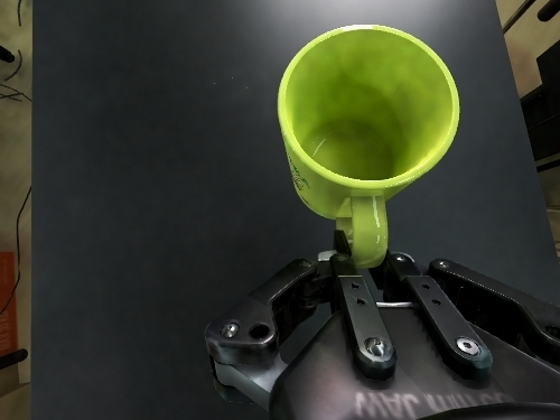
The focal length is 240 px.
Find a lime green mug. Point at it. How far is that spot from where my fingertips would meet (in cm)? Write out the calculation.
Where the fingertips would meet: at (354, 243), depth ~ 16.8 cm
Lime green mug: at (347, 143), depth ~ 20.0 cm
Forward = object depth - fingertip depth = 20.0 - 16.8 = 3.2 cm
Right of the fingertips ~ 0.1 cm
Down from the fingertips ~ -7.9 cm
Straight-line distance = sqrt(forward**2 + right**2 + down**2) = sqrt(3.2**2 + 0.1**2 + (-7.9)**2) = 8.5 cm
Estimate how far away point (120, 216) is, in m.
0.326
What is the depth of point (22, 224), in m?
1.054
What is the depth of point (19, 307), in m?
1.014
